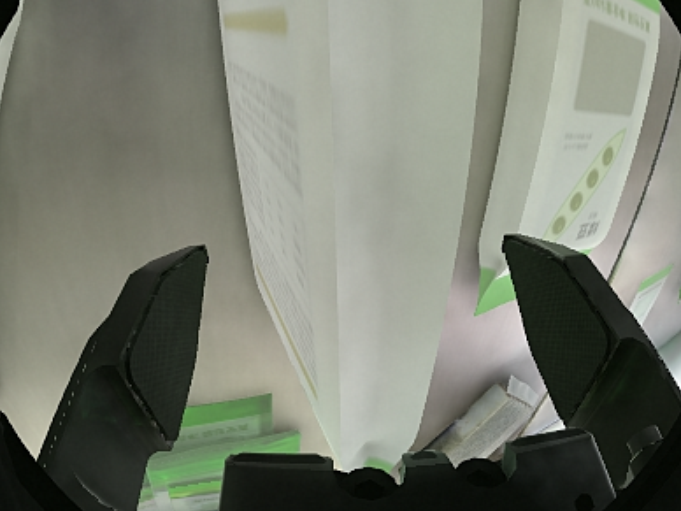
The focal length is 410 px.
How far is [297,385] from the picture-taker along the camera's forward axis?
0.298m

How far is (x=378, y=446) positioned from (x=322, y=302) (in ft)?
0.298

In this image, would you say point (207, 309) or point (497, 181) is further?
point (497, 181)

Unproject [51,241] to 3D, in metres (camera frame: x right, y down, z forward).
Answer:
(-0.142, -0.008, 0.168)

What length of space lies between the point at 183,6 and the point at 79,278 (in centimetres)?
14.2

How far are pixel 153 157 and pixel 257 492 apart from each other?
0.576 ft

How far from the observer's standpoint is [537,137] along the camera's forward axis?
221mm

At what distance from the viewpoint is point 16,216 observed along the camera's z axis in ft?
0.503

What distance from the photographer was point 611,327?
0.062 metres

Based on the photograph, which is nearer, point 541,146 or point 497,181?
point 541,146

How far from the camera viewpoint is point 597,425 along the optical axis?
0.070 metres

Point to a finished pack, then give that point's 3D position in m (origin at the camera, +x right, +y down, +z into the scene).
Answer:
[332,151], at (-0.001, -0.019, 0.072)

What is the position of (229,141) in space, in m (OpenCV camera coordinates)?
(-0.052, -0.054, 0.184)

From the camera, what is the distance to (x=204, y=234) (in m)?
0.203

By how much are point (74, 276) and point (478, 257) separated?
272mm

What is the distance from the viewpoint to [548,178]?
23.7cm

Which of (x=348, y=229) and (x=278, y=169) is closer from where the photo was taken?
(x=348, y=229)

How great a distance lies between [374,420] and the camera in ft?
0.465
